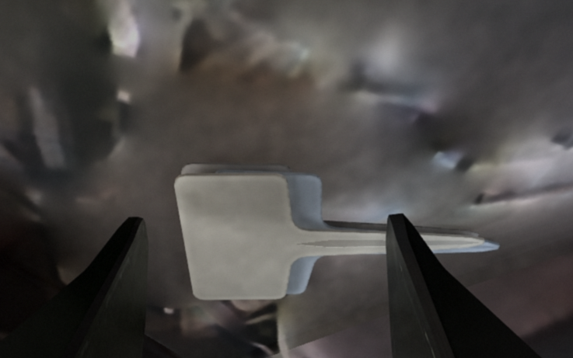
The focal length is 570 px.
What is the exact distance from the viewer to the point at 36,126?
0.533 ft

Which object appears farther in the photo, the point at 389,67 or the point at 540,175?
the point at 540,175

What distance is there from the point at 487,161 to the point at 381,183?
0.107ft

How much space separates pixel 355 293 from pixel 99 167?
0.349 feet

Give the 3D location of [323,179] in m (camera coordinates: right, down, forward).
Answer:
(0.012, 0.000, 0.179)

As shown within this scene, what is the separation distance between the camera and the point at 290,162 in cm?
17.3

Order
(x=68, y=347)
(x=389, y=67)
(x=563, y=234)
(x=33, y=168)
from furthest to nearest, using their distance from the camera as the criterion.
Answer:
(x=563, y=234) → (x=33, y=168) → (x=389, y=67) → (x=68, y=347)

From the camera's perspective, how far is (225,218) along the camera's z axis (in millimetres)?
181

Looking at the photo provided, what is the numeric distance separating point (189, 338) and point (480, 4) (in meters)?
0.173

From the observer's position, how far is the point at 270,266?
199mm

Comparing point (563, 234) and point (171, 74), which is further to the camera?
point (563, 234)

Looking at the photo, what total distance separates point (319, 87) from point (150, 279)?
0.337 feet

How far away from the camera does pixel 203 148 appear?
16.9 cm

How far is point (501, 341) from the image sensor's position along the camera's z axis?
0.399 feet

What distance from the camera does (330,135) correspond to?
166 mm

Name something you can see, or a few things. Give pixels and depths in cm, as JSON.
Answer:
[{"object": "tag", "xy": [224, 219], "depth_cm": 18.2}]

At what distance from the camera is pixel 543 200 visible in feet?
0.609

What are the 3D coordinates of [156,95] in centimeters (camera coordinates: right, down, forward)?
(-3.5, -2.3, 15.6)
